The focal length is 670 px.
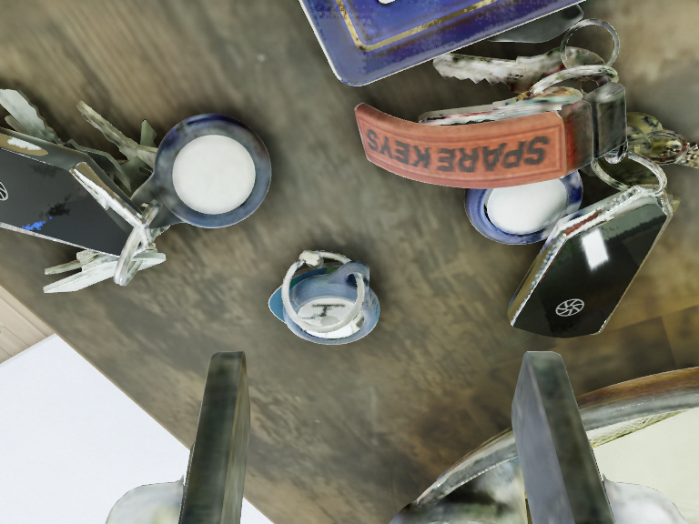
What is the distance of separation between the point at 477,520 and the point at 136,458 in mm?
1575

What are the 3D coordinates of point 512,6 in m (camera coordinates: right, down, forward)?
(0.040, -0.062, 0.164)

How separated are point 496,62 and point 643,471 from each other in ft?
0.681

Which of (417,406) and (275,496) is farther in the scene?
(275,496)

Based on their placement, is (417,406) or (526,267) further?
(417,406)

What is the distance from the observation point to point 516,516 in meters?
0.293

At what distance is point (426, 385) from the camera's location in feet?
0.989

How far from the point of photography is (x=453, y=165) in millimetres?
194

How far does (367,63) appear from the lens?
174mm

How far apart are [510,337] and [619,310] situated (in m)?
0.044

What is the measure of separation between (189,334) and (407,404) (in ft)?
0.341

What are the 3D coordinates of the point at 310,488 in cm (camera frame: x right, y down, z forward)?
(-2.1, 12.2, 36.1)

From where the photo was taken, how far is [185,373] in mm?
300

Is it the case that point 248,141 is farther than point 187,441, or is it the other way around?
point 187,441

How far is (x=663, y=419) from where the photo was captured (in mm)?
284

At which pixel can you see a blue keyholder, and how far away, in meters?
(334, 304), 0.253 meters

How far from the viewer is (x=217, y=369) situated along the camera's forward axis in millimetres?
124

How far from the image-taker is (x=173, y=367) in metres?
0.298
